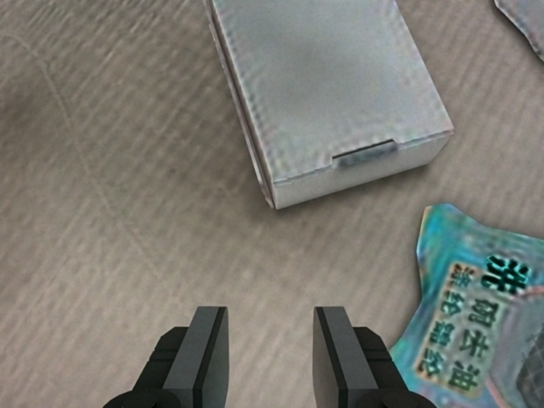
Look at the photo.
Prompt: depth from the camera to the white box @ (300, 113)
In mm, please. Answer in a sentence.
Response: Looking through the camera, the white box @ (300, 113) is about 230mm away.

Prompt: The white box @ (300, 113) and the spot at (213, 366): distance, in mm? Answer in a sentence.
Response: As the crow flies, the white box @ (300, 113) to the spot at (213, 366) is 160mm.

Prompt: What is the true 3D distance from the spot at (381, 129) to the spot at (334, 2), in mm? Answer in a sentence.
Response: A straight line from the spot at (381, 129) to the spot at (334, 2) would be 77mm long.

